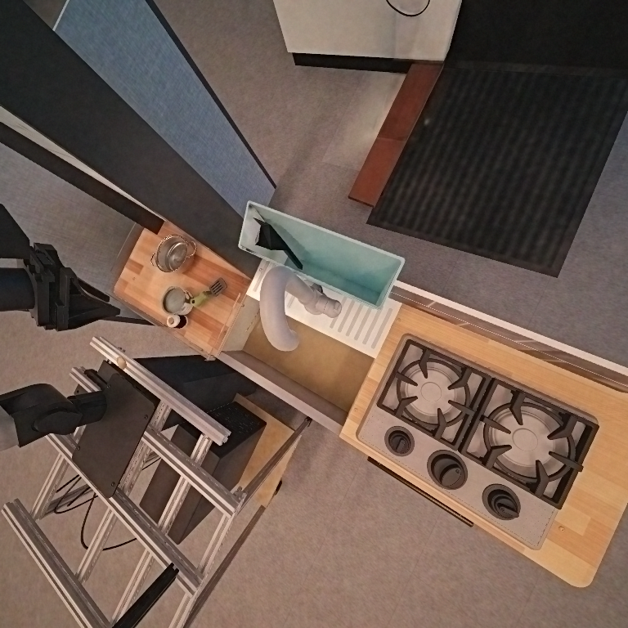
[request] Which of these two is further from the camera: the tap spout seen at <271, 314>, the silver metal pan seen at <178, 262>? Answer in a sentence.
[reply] Of the tap spout seen at <271, 314> and the silver metal pan seen at <178, 262>, the one sitting further away is the silver metal pan.
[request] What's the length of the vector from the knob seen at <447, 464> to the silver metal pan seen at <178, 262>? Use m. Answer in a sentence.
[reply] The distance of the knob seen at <447, 464> from the silver metal pan seen at <178, 262> is about 0.707 metres.
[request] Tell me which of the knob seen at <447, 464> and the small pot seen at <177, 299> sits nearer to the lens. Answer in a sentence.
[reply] Comparing the knob seen at <447, 464> with the small pot seen at <177, 299>, the nearer to the camera is the knob.
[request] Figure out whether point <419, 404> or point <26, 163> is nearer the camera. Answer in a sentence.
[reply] Between point <26, 163> and point <419, 404>, the lens is nearest to point <419, 404>.
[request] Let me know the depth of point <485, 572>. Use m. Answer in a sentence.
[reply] The camera depth at point <485, 572> is 0.733 metres.
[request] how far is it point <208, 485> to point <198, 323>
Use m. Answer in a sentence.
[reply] Between point <208, 485> and point <198, 323>, the distance is 0.326 metres.
